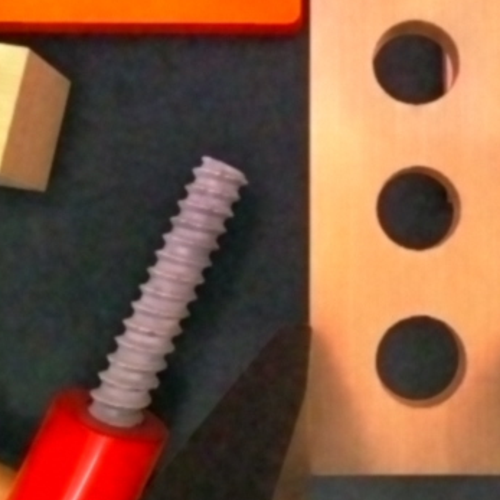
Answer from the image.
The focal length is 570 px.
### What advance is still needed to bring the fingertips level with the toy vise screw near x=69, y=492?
Approx. 0.5 inches.

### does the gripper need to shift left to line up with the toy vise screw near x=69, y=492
yes

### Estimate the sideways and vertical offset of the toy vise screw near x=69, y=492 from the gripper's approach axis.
Left by 2.3 inches / down by 1.7 inches.

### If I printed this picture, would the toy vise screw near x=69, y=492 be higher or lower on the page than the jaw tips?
Lower.

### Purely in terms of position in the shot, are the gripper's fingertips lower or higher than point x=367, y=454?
Higher.

